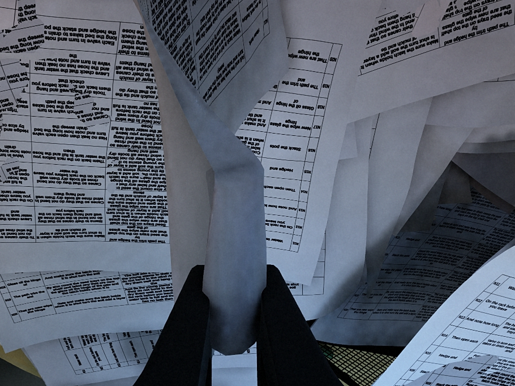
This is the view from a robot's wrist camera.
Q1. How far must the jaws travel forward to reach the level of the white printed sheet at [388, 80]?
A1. 26.0 cm

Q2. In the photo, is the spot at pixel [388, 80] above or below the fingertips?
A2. Above

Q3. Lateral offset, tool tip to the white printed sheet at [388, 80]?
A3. Right by 9.3 cm

